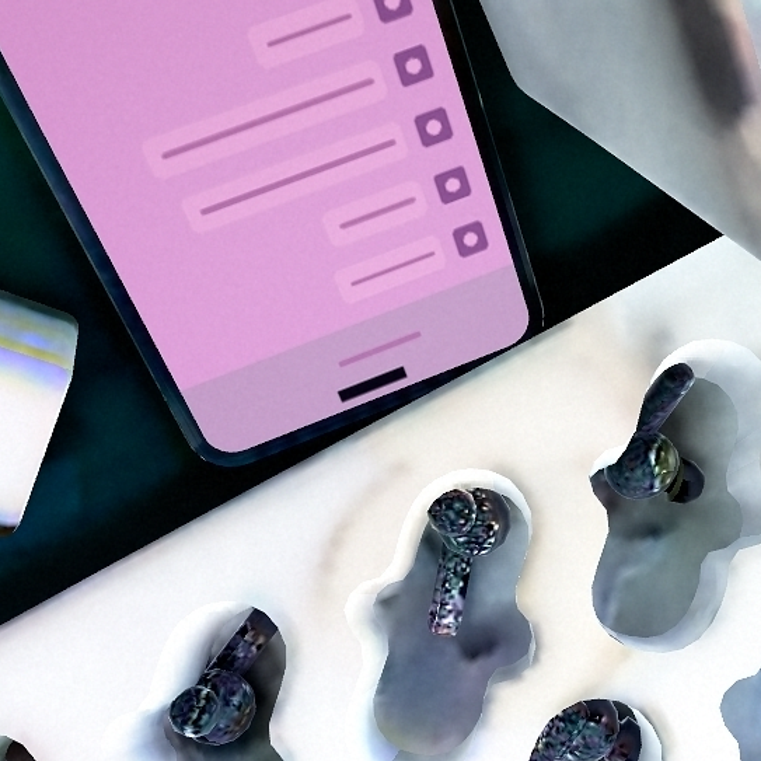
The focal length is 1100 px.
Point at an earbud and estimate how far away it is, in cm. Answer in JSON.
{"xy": [210, 715], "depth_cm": 21.3}
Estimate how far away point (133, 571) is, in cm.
19.5
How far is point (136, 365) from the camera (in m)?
0.215
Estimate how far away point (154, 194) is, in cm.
19.2
